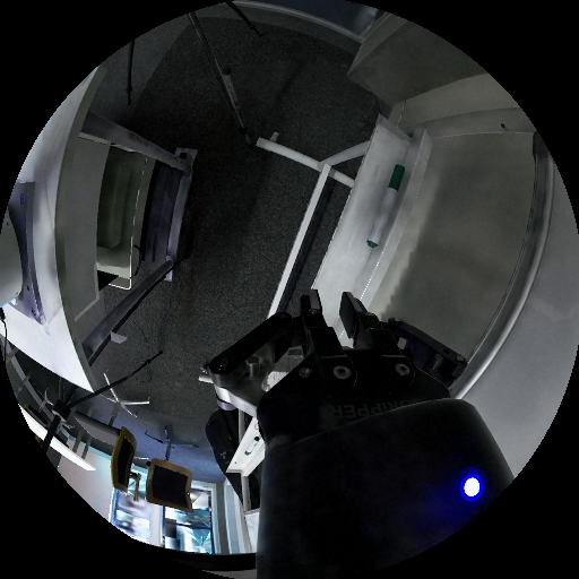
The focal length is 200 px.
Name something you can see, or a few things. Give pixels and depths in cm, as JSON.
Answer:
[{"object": "chair", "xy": [127, 450], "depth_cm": 77.6}]

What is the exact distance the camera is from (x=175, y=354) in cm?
109.5

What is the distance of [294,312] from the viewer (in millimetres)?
1105

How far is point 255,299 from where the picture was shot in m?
1.03

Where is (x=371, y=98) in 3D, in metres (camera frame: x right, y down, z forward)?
(0.425, -0.987, 0.657)

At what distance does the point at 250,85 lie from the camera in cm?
57.2

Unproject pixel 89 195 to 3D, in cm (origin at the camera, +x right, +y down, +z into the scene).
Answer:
(-50.6, -23.9, 29.3)

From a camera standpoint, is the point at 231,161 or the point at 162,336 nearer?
the point at 231,161

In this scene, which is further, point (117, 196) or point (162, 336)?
point (162, 336)

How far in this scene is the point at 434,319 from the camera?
1.386ft

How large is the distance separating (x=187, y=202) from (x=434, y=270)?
96.9cm

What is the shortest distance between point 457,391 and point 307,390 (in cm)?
14.3

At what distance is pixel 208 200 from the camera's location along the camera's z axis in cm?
78.8

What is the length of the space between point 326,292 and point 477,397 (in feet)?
0.81

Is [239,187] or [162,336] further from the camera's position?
[162,336]

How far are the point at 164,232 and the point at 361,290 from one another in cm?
83.8

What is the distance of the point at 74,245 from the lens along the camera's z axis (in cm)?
28.9

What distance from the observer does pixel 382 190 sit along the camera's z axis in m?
0.26
